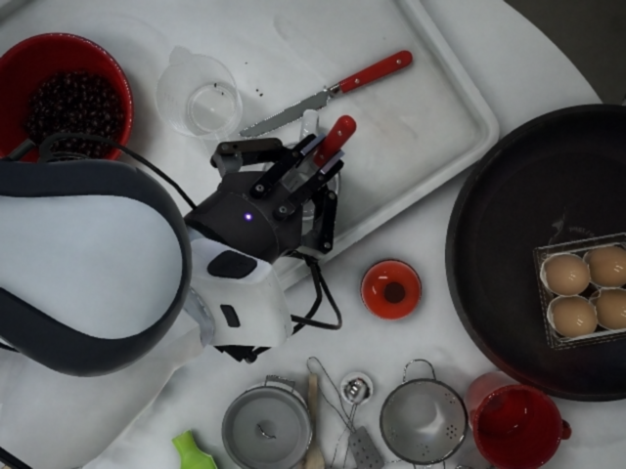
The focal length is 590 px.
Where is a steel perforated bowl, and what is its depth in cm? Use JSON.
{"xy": [418, 413], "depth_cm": 67.5}
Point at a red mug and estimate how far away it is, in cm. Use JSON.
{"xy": [533, 427], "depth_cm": 65.2}
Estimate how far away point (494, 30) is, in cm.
65.9
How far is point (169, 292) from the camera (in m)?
0.273
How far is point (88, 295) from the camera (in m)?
0.246
